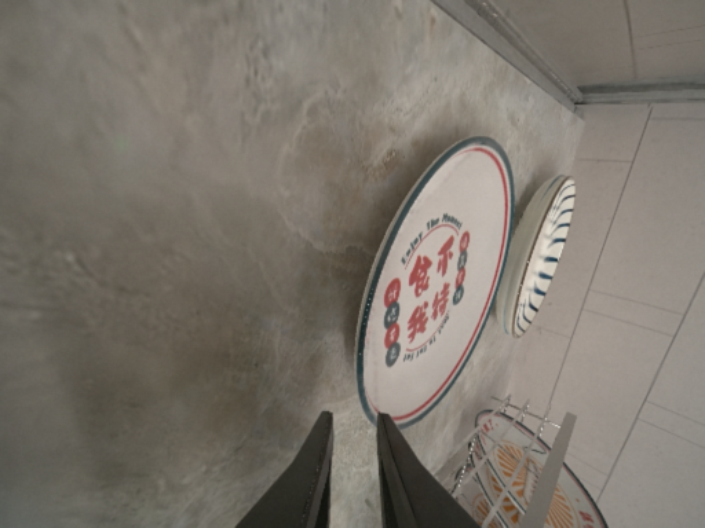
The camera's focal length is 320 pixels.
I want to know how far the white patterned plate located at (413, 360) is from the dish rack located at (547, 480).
They're about 187 mm apart.
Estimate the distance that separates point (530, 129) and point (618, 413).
Around 549 mm.
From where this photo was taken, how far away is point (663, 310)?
About 493 mm from the camera.
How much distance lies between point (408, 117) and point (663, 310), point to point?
The distance is about 577 mm.
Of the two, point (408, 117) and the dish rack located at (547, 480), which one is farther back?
The dish rack located at (547, 480) is further away.
